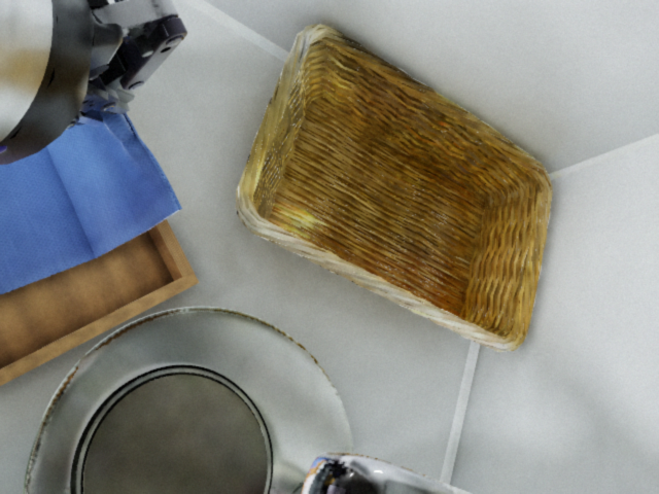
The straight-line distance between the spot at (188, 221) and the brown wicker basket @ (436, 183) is 21.5 centimetres.
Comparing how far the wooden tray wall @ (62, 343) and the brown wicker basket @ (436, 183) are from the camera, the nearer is the wooden tray wall.
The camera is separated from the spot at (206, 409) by 46.9 centimetres.
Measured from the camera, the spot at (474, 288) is 59.7 centimetres away.
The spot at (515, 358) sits 55.4 centimetres from the camera.
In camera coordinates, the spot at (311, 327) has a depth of 52.9 centimetres.
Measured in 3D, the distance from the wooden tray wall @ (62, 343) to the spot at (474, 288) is 32.6 centimetres.
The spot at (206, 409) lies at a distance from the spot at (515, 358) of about 23.6 centimetres.
